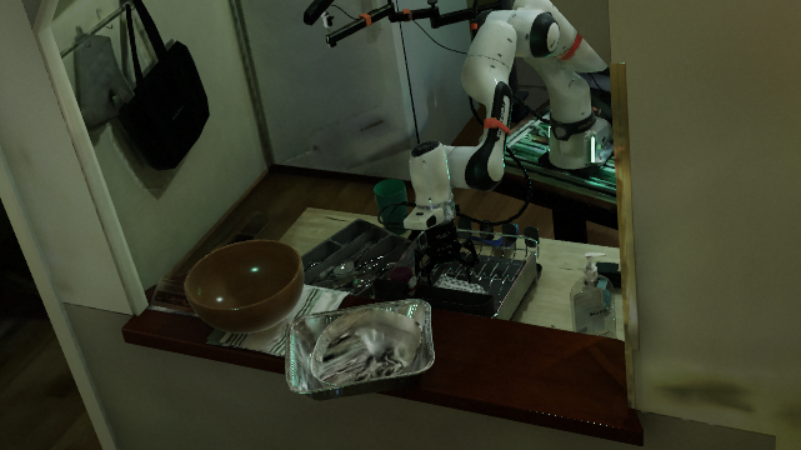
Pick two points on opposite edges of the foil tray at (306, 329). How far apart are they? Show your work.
Real size ≈ 32.0 cm
Edge pixels: (285, 361), (432, 339)
Apparent size = √((432 - 285)² + (361 - 339)²) = 149 px
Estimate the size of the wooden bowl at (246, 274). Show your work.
Real size ≈ 26.6 cm
Edge pixels: (191, 305), (303, 268)
Apparent size = √((303 - 191)² + (305 - 268)²) = 118 px
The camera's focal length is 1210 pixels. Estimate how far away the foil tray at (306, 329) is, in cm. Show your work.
Distance = focal length · real size / apparent size = 1210 · 32.0 / 149 = 259.9 cm
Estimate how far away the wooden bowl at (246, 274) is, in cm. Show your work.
Distance = focal length · real size / apparent size = 1210 · 26.6 / 118 = 272.8 cm
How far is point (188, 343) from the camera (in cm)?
283.2
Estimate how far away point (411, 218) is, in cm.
276.7
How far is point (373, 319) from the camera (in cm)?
270.2
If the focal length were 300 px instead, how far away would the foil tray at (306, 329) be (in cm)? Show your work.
Distance = focal length · real size / apparent size = 300 · 32.0 / 149 = 64.4 cm
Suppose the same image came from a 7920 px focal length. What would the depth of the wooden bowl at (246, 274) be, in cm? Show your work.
Distance = focal length · real size / apparent size = 7920 · 26.6 / 118 = 1785.4 cm
